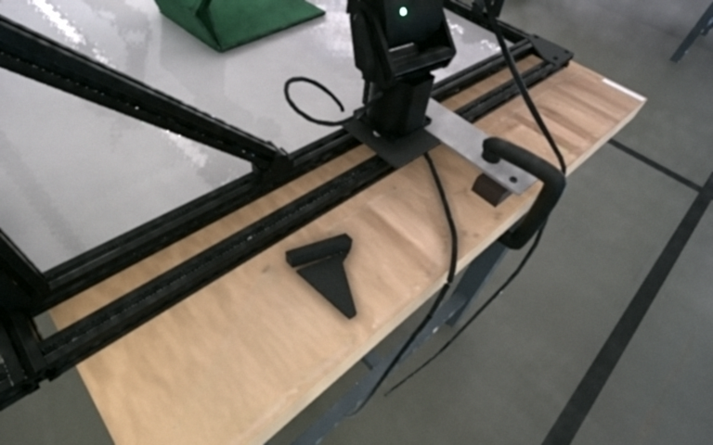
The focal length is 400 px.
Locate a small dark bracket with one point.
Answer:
[333, 275]

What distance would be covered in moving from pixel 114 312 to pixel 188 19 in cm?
40.2

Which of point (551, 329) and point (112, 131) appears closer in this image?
point (112, 131)

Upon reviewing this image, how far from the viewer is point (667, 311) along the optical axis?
128.5 cm

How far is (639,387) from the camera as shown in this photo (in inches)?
43.89

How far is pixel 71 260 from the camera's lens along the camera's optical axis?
1.016 feet

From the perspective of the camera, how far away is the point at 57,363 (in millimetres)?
265

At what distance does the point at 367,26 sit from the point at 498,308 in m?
1.070

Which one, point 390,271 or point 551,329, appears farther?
point 551,329

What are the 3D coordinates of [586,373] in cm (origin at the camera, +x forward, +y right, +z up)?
(112.3, 64.5, -42.4)

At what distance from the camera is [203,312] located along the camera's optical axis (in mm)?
315

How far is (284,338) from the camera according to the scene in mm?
308

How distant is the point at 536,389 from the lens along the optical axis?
107.9 cm

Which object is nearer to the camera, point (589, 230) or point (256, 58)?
point (256, 58)

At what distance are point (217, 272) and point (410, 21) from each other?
10.75 inches

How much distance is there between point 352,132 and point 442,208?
5.07 inches

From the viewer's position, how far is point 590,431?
1.026 m

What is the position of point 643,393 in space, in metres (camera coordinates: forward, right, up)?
(1.104, 0.793, -0.473)
